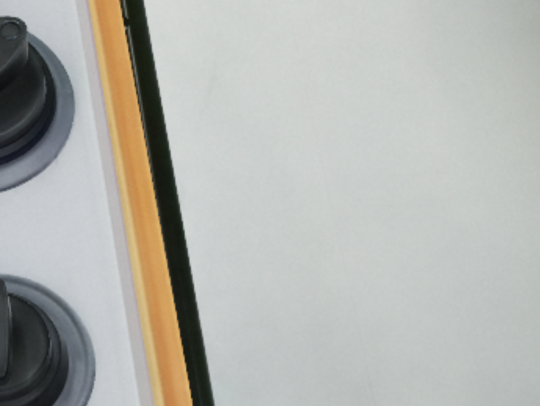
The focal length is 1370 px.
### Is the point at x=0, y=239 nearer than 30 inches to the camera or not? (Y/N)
Y

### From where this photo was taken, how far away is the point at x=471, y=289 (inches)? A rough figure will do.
about 42 inches

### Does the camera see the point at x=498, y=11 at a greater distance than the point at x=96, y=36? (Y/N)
Y

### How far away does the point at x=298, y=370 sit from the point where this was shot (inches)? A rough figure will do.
about 40 inches

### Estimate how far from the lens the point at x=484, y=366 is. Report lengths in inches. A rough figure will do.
about 41 inches

